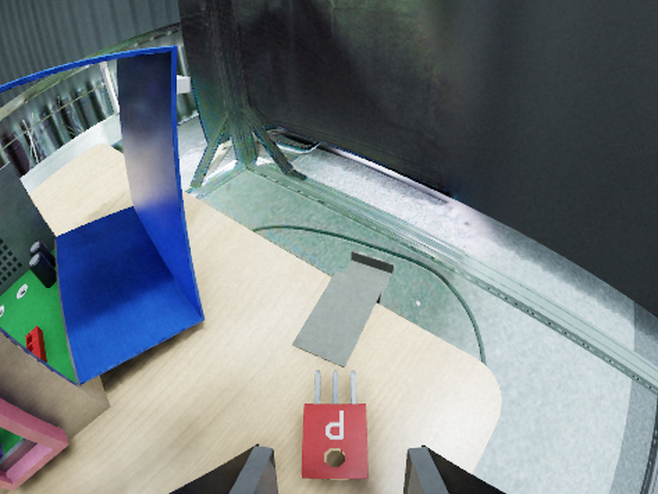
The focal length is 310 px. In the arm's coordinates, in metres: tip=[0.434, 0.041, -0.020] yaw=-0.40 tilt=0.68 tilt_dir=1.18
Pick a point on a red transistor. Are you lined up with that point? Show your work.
Red transistor: at (338, 429)
Going straight down, the gripper lands at: (341, 481)
Offset right in the picture ≈ -0.001 m
Offset up in the picture ≈ 0.021 m
Picture right, in the arm's axes = (cos(yaw), sin(yaw)) = (cos(-0.40), sin(-0.40)) = (0.921, -0.389)
Picture up, in the arm's axes = (-sin(yaw), cos(yaw)) = (0.389, 0.921)
Move = offset right * picture right + offset up * picture up = -0.001 * (0.921, -0.389) + 0.021 * (0.389, 0.921) = (0.007, 0.020) m
Target = tip + move = (0.434, 0.041) + (0.007, 0.020) = (0.441, 0.061) m
Length of the move = sqrt(0.007^2 + 0.020^2) = 0.021 m
Lined up (within 0.02 m)? 0.021 >= 0.02, so no
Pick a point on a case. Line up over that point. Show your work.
Case: at (106, 306)
Going straight down, the gripper lands at: (341, 481)
Offset right in the picture ≈ -0.136 m
Offset up in the picture ≈ 0.071 m
Picture right, in the arm's axes = (cos(yaw), sin(yaw)) = (cos(-0.40), sin(-0.40)) = (0.921, -0.389)
Picture up, in the arm's axes = (-sin(yaw), cos(yaw)) = (0.389, 0.921)
Move = offset right * picture right + offset up * picture up = -0.136 * (0.921, -0.389) + 0.071 * (0.389, 0.921) = (-0.098, 0.118) m
Target = tip + move = (0.434, 0.041) + (-0.098, 0.118) = (0.336, 0.159) m
Length of the move = sqrt((-0.098)^2 + 0.118^2) = 0.153 m
Lined up already (within 0.02 m)? 0.153 >= 0.02, so no
